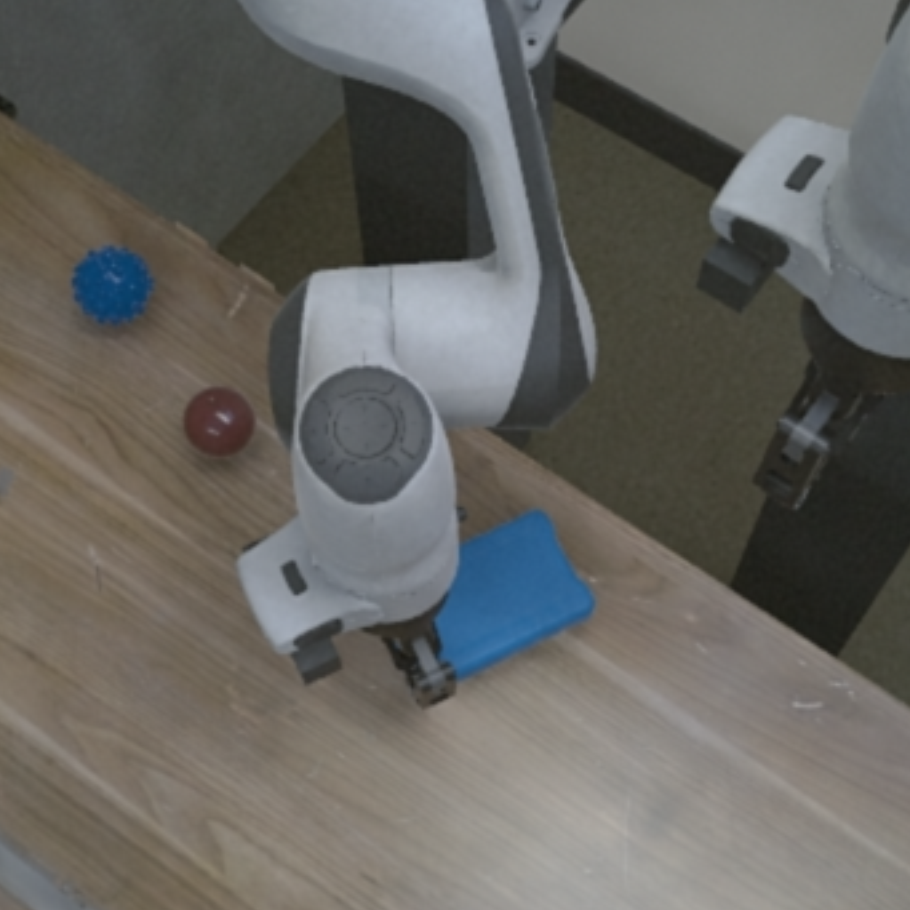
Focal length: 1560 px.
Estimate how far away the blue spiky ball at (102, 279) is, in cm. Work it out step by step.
Actual size ≈ 6.0 cm
Edges: (77, 265), (146, 304)
Size in pixels = √((146 − 77)² + (304 − 265)²) = 79 px
Distance = focal length × actual size ÷ size in pixels = 1560 × 6.0 ÷ 79 = 118.5 cm
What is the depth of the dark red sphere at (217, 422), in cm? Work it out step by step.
Actual size ≈ 5.4 cm
Edges: (181, 422), (255, 422)
Size in pixels = 255 − 181 = 74 px
Distance = focal length × actual size ÷ size in pixels = 1560 × 5.4 ÷ 74 = 113.8 cm
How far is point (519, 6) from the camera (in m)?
1.31
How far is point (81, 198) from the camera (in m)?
1.29
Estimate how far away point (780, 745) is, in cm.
108.8
